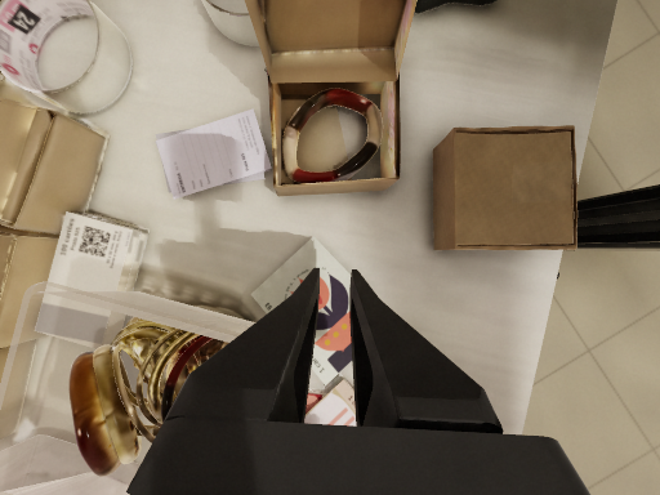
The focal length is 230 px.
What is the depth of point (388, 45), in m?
0.14
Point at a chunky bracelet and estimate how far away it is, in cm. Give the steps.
Location: (94, 451)
Edge pixels: (75, 358), (104, 475)
Size in the image = √((104 - 75)² + (475 - 358)²) = 121 px
Physical size ≈ 6.5 cm
Distance from the camera = focal length · physical size / size in the image = 230 · 6.5 / 121 = 12.4 cm
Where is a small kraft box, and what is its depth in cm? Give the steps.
Location: (513, 178)
Edge pixels: (505, 127), (505, 250)
Size in the image = 250 - 127 = 123 px
Physical size ≈ 7.6 cm
Distance from the camera = focal length · physical size / size in the image = 230 · 7.6 / 123 = 14.2 cm
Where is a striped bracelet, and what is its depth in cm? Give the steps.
Location: (313, 177)
Edge pixels: (283, 135), (382, 135)
Size in the image = 382 - 283 = 99 px
Physical size ≈ 6.9 cm
Distance from the camera = focal length · physical size / size in the image = 230 · 6.9 / 99 = 16.0 cm
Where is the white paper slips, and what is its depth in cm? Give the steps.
Location: (191, 168)
Edge pixels: (165, 169), (262, 138)
Size in the image = √((262 - 165)² + (169 - 138)²) = 102 px
Physical size ≈ 7.9 cm
Distance from the camera = focal length · physical size / size in the image = 230 · 7.9 / 102 = 17.8 cm
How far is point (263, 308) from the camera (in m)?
0.17
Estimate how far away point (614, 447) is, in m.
0.90
